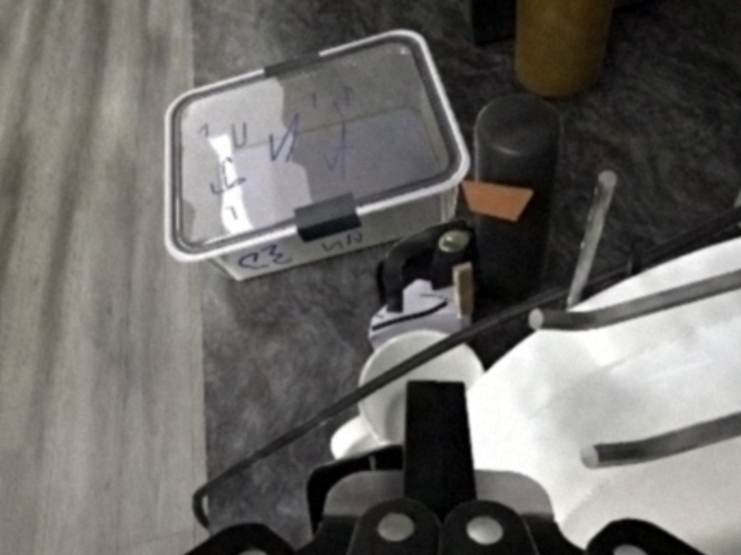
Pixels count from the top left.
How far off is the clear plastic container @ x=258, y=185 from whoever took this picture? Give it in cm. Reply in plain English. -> From where the picture was taken, the clear plastic container @ x=258, y=185 is about 49.8 centimeters away.
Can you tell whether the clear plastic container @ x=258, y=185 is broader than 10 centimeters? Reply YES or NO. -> YES
